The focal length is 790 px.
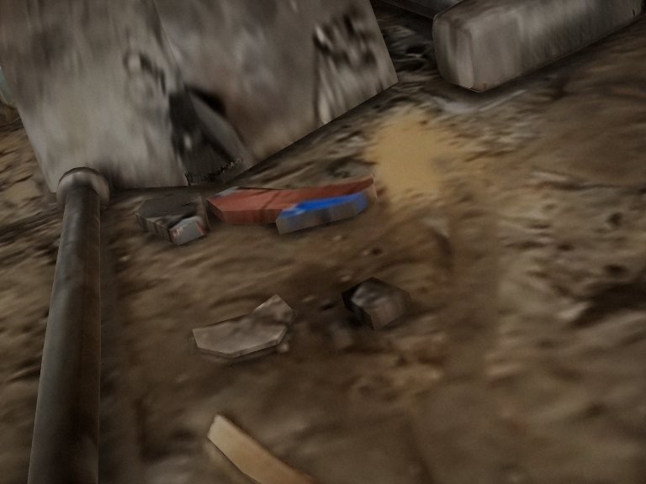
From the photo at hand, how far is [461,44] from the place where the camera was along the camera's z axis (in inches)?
12.57

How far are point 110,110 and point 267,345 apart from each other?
0.493ft

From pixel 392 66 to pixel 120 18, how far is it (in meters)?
0.12

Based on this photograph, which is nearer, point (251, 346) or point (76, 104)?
point (251, 346)

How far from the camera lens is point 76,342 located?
0.718 ft

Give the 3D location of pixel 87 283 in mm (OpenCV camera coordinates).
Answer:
(-75, 13, 250)

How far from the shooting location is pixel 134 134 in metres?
0.33

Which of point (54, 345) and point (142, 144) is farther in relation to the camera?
point (142, 144)

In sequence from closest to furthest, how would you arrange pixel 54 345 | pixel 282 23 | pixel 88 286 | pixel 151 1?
pixel 54 345
pixel 88 286
pixel 151 1
pixel 282 23

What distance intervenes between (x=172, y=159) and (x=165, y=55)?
1.75 inches

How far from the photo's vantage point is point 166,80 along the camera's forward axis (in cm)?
30.4

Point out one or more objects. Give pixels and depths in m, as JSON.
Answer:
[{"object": "small light brown strip", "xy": [230, 437], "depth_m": 0.191}, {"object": "dark angular block", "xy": [190, 214], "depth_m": 0.292}, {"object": "small angular chunk", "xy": [361, 297], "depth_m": 0.221}, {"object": "blue grey scrap", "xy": [313, 208], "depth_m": 0.274}, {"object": "long metal bar", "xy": [53, 441], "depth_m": 0.184}, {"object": "flat angular shard", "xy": [267, 319], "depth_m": 0.230}]

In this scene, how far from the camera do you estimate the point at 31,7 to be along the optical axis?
0.31m

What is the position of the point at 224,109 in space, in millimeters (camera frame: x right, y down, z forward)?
(-39, -53, 312)

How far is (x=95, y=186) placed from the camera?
31.9 centimetres

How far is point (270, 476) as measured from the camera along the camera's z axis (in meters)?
0.18

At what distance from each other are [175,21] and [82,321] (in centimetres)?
12.5

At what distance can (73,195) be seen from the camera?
30.8 centimetres
